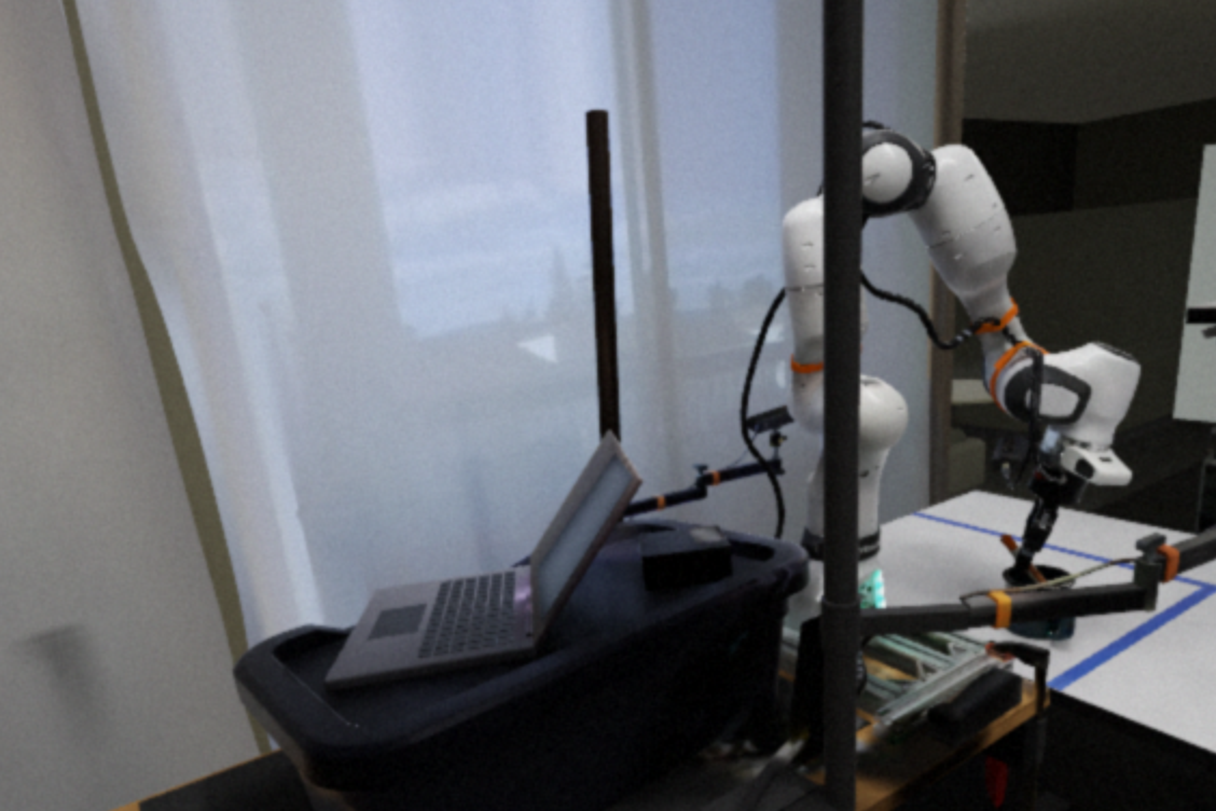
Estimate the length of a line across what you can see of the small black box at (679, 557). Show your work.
True size ≈ 11.5 cm
Edge pixels: (642, 562), (730, 551)
Size in pixels = √((730 − 642)² + (562 − 551)²) = 89 px
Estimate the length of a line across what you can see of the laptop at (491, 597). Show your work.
True size ≈ 34.7 cm
Edge pixels: (363, 685), (631, 502)
Size in pixels = √((631 − 363)² + (685 − 502)²) = 325 px
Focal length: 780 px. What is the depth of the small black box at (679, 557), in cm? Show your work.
Distance from the camera = focal length × true size ÷ size in pixels = 780 × 11.5 ÷ 89 = 100.8 cm
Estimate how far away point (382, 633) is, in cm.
94.4
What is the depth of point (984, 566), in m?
1.53
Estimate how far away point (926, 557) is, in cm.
159.8
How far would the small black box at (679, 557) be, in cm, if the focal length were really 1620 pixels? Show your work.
Distance from the camera = focal length × true size ÷ size in pixels = 1620 × 11.5 ÷ 89 = 209.3 cm
